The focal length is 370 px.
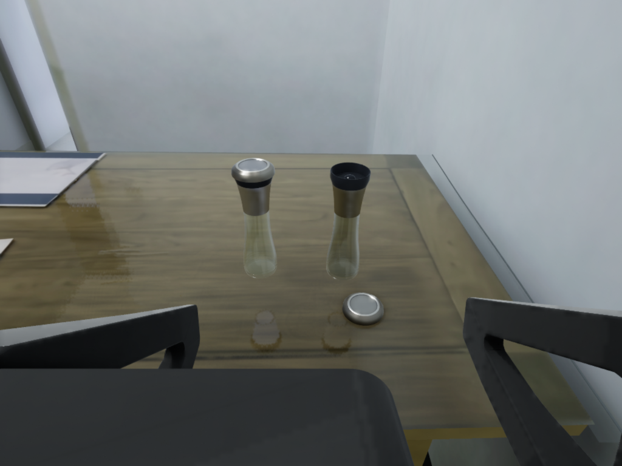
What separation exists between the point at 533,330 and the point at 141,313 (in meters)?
0.095

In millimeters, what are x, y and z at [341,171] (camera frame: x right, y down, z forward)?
(46, -95, 576)

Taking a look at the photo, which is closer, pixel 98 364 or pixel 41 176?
pixel 98 364

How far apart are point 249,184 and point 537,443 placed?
18.97 inches

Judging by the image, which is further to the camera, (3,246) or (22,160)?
(22,160)

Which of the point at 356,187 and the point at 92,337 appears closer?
the point at 92,337

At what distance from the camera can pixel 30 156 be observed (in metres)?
1.037

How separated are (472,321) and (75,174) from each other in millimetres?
1069

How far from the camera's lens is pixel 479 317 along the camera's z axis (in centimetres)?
11.3

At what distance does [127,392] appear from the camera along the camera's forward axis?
43 millimetres

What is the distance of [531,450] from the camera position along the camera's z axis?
0.089 m

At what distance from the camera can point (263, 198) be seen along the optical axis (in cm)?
55.9

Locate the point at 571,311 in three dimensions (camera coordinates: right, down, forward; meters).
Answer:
(0.053, 0.016, 0.076)

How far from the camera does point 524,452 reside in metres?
0.092

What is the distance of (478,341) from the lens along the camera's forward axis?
0.373ft

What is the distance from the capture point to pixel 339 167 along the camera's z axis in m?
0.572

